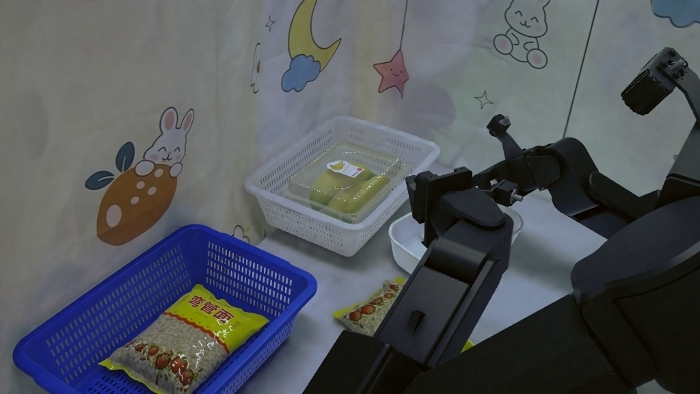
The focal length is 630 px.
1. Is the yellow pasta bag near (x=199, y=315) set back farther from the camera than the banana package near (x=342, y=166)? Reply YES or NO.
NO
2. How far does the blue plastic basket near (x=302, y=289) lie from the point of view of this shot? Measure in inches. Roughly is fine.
38
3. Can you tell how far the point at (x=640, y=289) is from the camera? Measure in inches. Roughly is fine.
18
